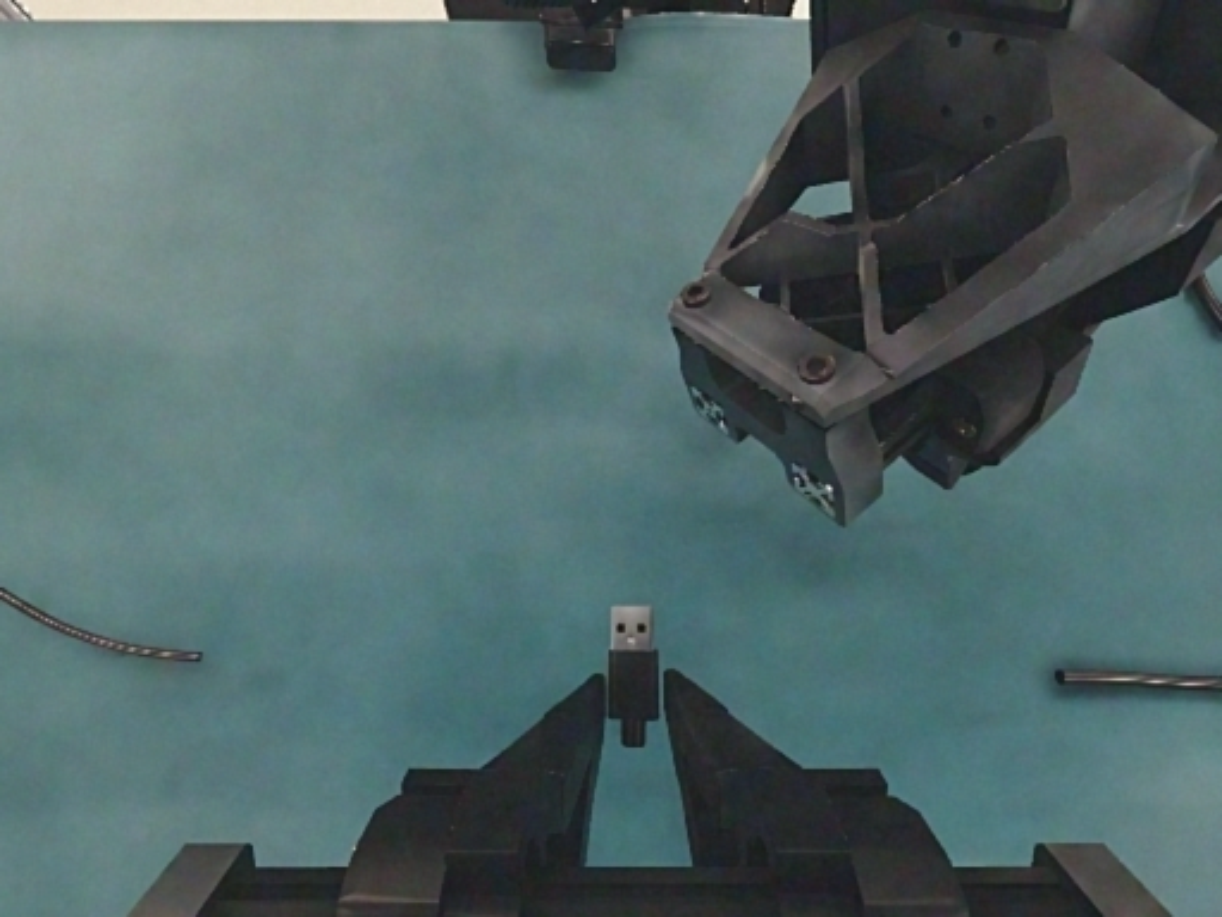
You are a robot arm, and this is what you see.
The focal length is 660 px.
The true length of the usb plug seen at x=633, y=665, not its pixel size, is 4cm.
